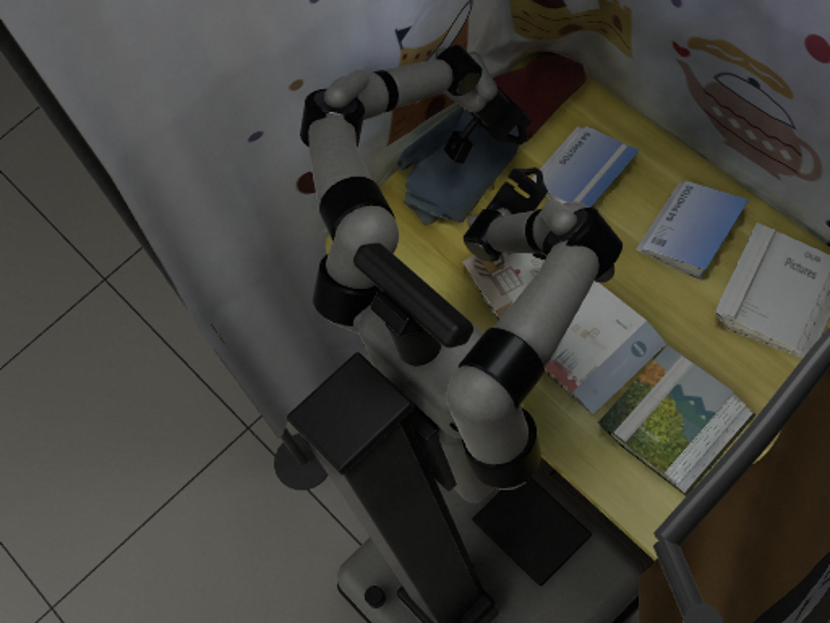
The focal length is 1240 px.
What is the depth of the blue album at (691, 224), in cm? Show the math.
Real size ≈ 15.6 cm
Edge pixels: (667, 264), (713, 190)
Size in pixels = √((713 − 667)² + (264 − 190)²) = 87 px
Depth = focal length × real size / size in pixels = 1240 × 15.6 / 87 = 222.3 cm
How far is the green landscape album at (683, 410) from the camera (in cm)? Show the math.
Real size ≈ 18.3 cm
Edge pixels: (640, 461), (713, 376)
Size in pixels = √((713 − 640)² + (461 − 376)²) = 112 px
Depth = focal length × real size / size in pixels = 1240 × 18.3 / 112 = 202.6 cm
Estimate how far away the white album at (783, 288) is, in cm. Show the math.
Real size ≈ 18.8 cm
Edge pixels: (759, 342), (804, 243)
Size in pixels = √((804 − 759)² + (342 − 243)²) = 109 px
Depth = focal length × real size / size in pixels = 1240 × 18.8 / 109 = 213.9 cm
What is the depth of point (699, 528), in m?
0.909
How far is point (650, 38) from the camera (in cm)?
198.3
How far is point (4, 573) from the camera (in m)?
2.875
